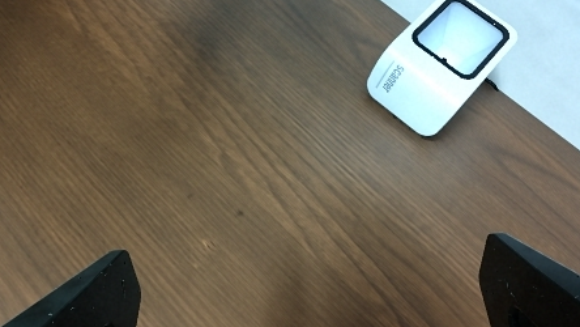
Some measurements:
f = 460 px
Distance from camera: which is greater, point 111,253 or the white barcode scanner at 430,54?
white barcode scanner at 430,54

I need the actual distance from point 186,41 to the white barcode scanner at 430,54, not the on-screen one. Use centimeters.
23.4

what is distance of point 186,41 to the camera
Use centimeters.
44.3

How far is point 162,300 from where the picture was taken (centimeters)?
29.3

Estimate the true distance between point 111,253 and point 536,86. Use centimeters.
56.0

In this picture, how far from the camera is point 146,111 (centimeters)?
37.8

